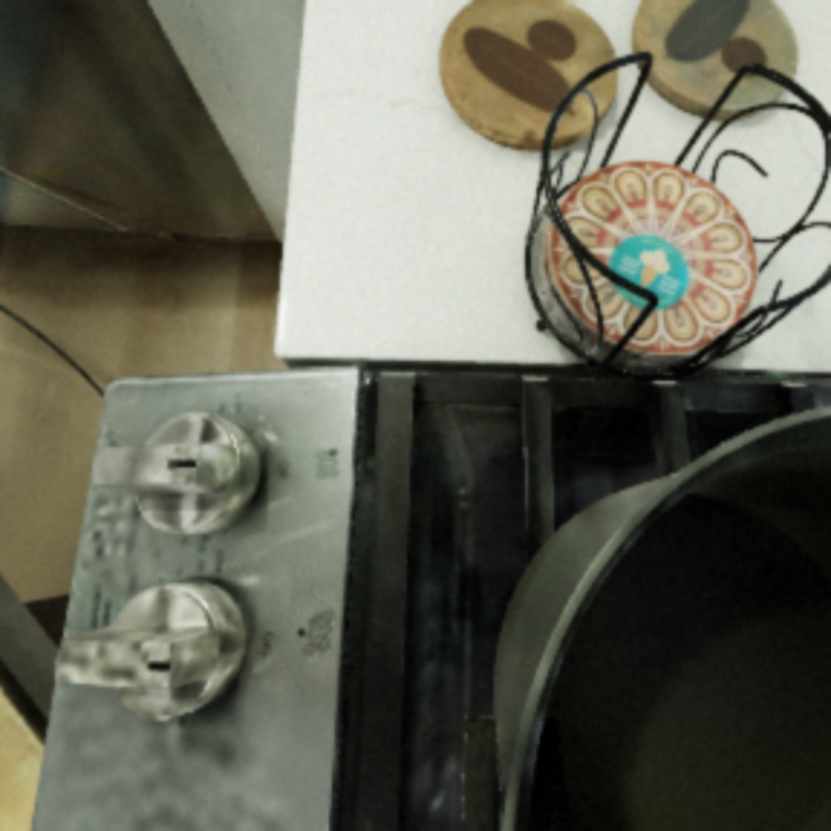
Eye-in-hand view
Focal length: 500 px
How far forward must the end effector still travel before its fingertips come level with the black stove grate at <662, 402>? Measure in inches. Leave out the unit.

5.0

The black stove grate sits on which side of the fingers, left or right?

right

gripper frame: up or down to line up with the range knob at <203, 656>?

down

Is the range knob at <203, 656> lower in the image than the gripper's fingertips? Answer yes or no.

no

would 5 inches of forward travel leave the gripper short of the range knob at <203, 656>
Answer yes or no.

no

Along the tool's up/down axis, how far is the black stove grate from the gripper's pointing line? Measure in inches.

1.8 up

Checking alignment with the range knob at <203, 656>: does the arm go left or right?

left

